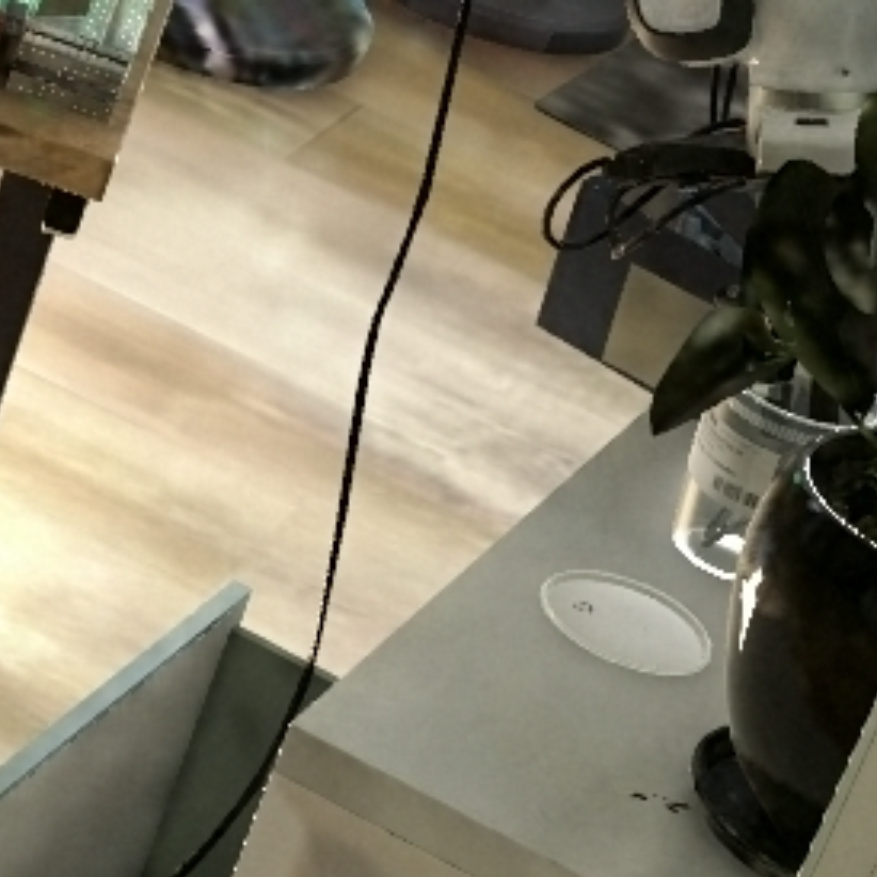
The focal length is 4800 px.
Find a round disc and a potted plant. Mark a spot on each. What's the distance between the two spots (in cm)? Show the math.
Round disc: at (600, 616), depth ≈ 303.2 cm
Potted plant: at (852, 513), depth ≈ 279.7 cm
Gap in the image plane ≈ 15.3 cm
Depth gap = 303.2 − 279.7 = 23.5 cm
Straight-line distance = √(gap in the image plane² + depth gap²) = √(15.3² + 23.5²) = 28.0 cm
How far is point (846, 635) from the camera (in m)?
2.71
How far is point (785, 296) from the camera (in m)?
2.73
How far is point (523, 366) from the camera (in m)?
4.80
